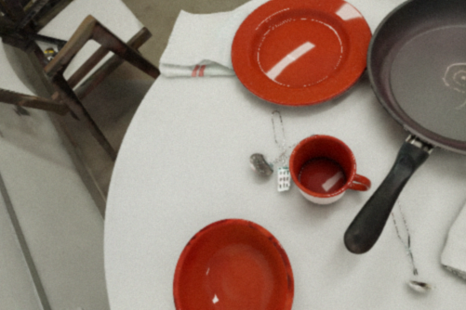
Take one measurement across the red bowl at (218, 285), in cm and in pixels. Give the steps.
Actual size: about 16.4 cm
Edge pixels: (173, 288), (293, 288)
Size in pixels = 293 - 173 = 120 px
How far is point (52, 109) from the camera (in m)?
1.146
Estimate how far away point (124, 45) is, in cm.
111.1
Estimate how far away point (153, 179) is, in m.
0.590
